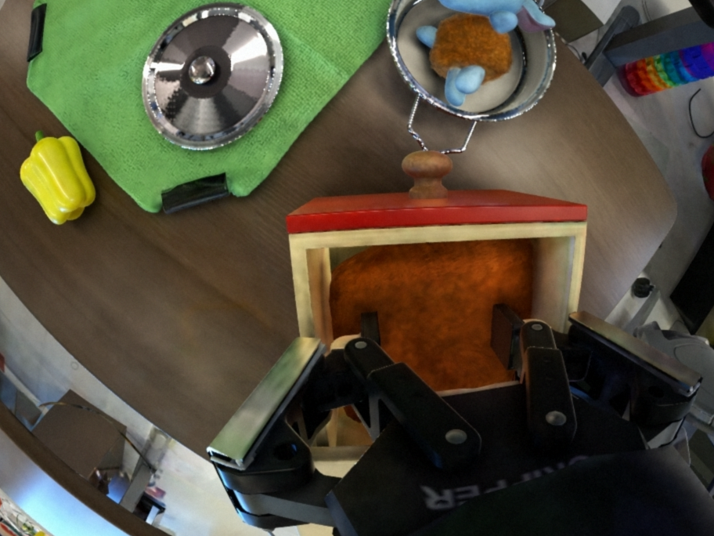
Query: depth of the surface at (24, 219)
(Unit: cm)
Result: 21.2 centimeters
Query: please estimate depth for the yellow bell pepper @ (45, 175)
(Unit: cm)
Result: 16.3 centimeters
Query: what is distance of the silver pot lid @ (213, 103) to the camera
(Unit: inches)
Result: 7.3 inches
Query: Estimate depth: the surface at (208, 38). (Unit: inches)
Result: 6.8 inches
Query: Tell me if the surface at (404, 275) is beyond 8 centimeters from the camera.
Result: yes
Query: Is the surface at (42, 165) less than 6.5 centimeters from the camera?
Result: no
